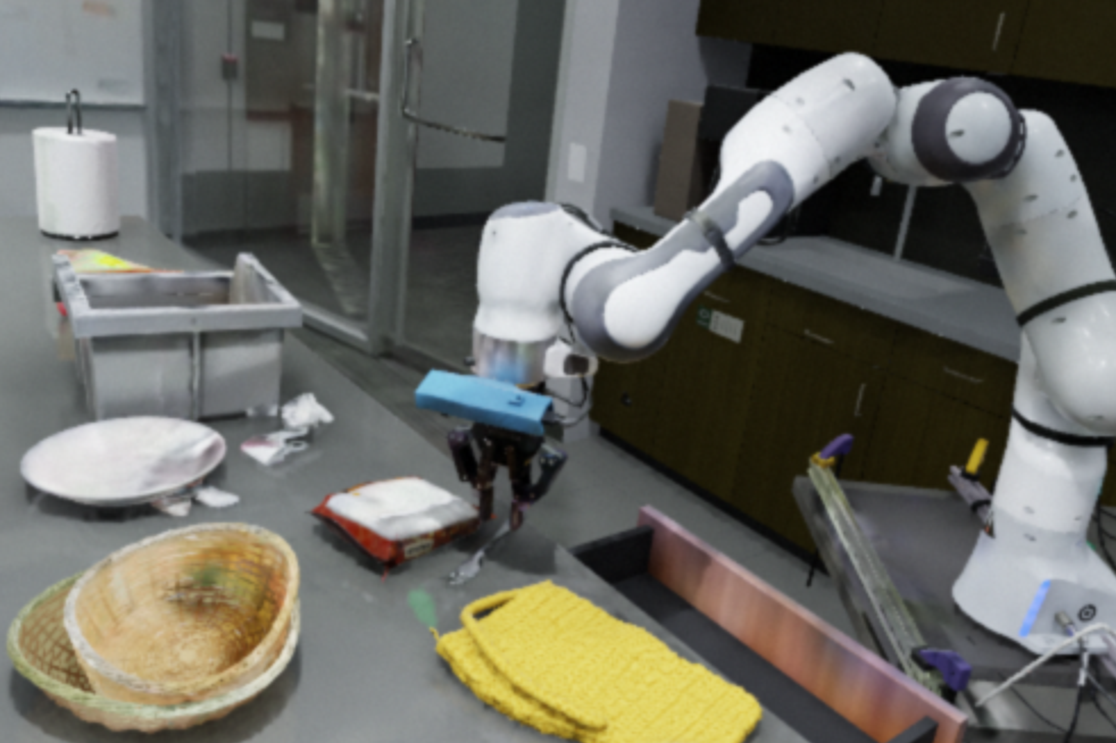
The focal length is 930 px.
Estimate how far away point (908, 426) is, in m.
2.54
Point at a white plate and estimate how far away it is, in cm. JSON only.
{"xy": [112, 462], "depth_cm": 112.9}
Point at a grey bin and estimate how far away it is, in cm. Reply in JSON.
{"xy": [198, 355], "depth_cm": 123.4}
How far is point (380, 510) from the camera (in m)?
1.03
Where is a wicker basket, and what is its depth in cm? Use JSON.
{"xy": [112, 594], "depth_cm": 84.2}
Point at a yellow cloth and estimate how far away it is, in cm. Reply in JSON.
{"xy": [553, 687], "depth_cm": 83.0}
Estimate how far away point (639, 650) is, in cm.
89.1
